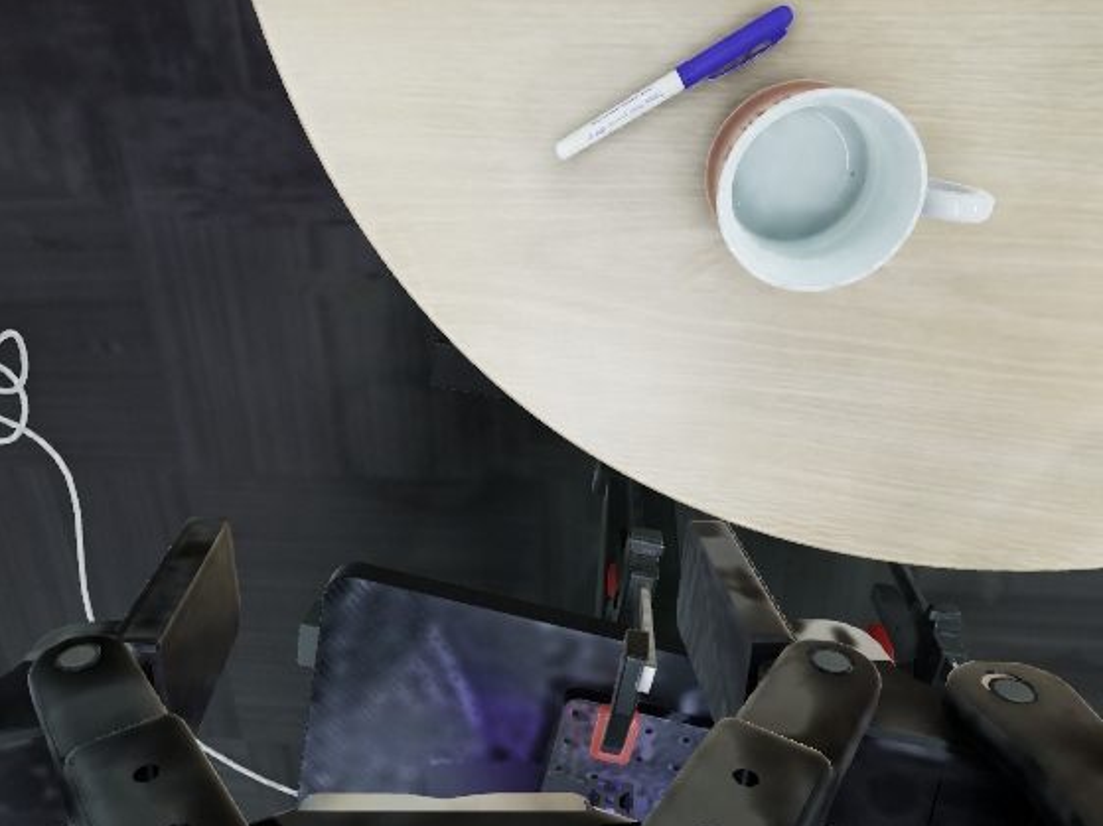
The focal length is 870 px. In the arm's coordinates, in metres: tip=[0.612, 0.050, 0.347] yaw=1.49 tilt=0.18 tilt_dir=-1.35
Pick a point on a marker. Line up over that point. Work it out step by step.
Marker: pixel (610, 125)
Where the gripper would land: (583, 198)
Offset right in the picture ≈ 0.014 m
Offset up in the picture ≈ 0.041 m
Picture right, in the arm's axes = (cos(yaw), sin(yaw)) = (cos(1.49), sin(1.49)) = (0.081, 0.997)
Picture up, in the arm's axes = (-sin(yaw), cos(yaw)) = (-0.997, 0.081)
Move = offset right * picture right + offset up * picture up = 0.014 * (0.081, 0.997) + 0.041 * (-0.997, 0.081) = (-0.040, 0.017) m
Goal = tip + move = (0.612, 0.050) + (-0.040, 0.017) = (0.572, 0.067) m
Distance to move = sqrt((-0.040)^2 + 0.017^2) = 0.043 m
Lined up to begin with (within 0.02 m)? 0.043 >= 0.02, so no
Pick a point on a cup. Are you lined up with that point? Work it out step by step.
Cup: pixel (802, 174)
Where the gripper would land: (583, 198)
Offset right in the picture ≈ 0.120 m
Offset up in the picture ≈ 0.017 m
Picture right, in the arm's axes = (cos(yaw), sin(yaw)) = (cos(1.49), sin(1.49)) = (0.081, 0.997)
Picture up, in the arm's axes = (-sin(yaw), cos(yaw)) = (-0.997, 0.081)
Move = offset right * picture right + offset up * picture up = 0.120 * (0.081, 0.997) + 0.017 * (-0.997, 0.081) = (-0.007, 0.121) m
Goal = tip + move = (0.612, 0.050) + (-0.007, 0.121) = (0.605, 0.171) m
Distance to move = sqrt((-0.007)^2 + 0.121^2) = 0.121 m
Lined up (within 0.02 m)? 0.121 >= 0.02, so no
